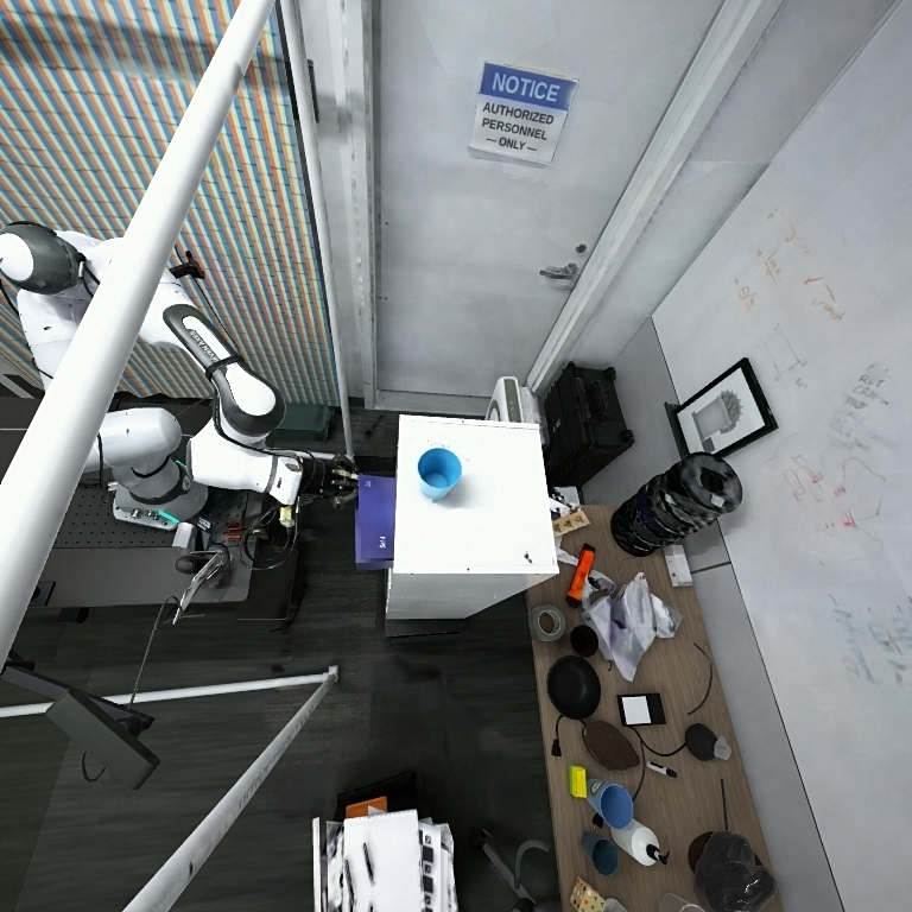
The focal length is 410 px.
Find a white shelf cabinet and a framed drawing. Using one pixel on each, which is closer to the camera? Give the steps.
White shelf cabinet: at (443, 543), depth ≈ 71.8 cm
Framed drawing: at (726, 406), depth ≈ 136.1 cm
Depths: 71.8 < 136.1
Closer: white shelf cabinet
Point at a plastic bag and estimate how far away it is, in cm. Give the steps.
Location: (627, 634)
Edges: (633, 578), (633, 678)
Apparent size = 678 - 578 = 100 px
True size ≈ 30.3 cm
Distance from the camera = focal length * true size / apparent size = 410 * 30.3 / 100 = 124.2 cm
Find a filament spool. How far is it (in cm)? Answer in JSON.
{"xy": [685, 527], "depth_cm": 127.5}
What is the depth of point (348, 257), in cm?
151.3
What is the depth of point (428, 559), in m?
0.700
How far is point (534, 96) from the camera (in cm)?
119.5
